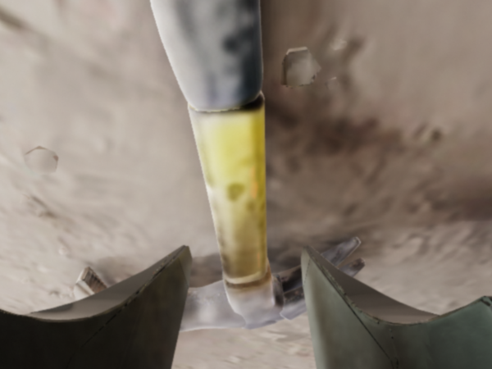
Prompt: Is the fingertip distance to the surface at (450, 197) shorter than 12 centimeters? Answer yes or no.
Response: Yes.

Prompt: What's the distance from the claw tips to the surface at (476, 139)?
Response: Roughly 9.6 centimeters.

